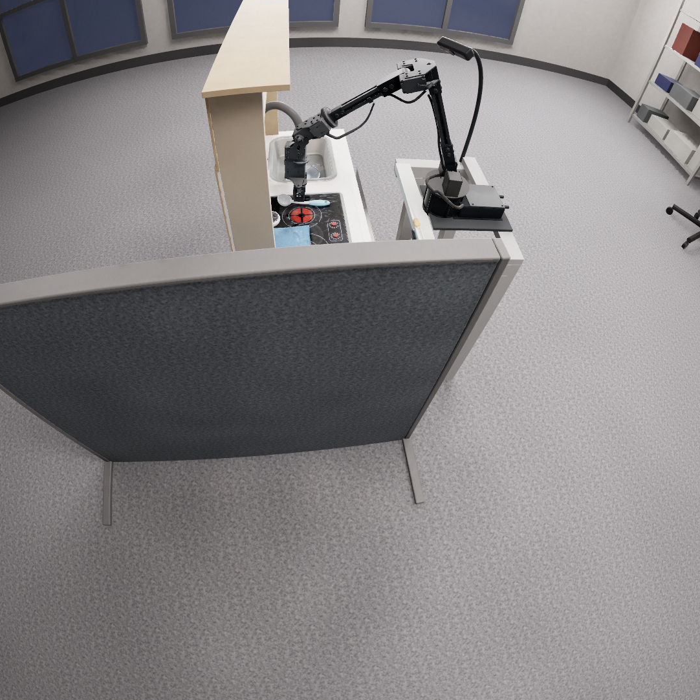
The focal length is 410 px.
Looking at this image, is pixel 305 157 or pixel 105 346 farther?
pixel 305 157

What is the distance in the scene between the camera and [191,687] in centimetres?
86.9

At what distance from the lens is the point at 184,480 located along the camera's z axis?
47.43 inches

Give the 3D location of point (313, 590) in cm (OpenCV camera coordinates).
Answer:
(-11.4, 71.4, 106.5)

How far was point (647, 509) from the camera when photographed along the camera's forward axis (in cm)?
119.1

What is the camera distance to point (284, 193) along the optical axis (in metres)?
0.96

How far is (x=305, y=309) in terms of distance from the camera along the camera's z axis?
61.4 cm

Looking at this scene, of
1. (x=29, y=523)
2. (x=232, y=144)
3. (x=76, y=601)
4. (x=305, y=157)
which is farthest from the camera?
(x=29, y=523)

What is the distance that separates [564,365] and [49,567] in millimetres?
2068

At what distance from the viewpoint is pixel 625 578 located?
41.91 inches

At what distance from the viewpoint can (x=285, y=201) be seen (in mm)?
929

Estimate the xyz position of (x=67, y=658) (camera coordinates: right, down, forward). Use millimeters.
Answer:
(-927, 1019, 838)

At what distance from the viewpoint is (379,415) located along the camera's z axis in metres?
1.07

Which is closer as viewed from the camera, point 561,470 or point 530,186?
point 561,470

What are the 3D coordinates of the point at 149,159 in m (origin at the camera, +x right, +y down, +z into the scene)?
(-1.205, -1.108, 2.042)

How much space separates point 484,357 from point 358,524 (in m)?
0.77

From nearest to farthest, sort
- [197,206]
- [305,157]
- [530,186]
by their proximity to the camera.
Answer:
[305,157] < [197,206] < [530,186]

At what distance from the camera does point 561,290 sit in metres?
1.70

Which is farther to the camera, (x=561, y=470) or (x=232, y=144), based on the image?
(x=561, y=470)

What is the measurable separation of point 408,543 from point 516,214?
1683 mm

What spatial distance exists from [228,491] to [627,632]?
1475mm

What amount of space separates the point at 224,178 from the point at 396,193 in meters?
1.55

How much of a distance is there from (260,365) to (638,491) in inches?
57.16
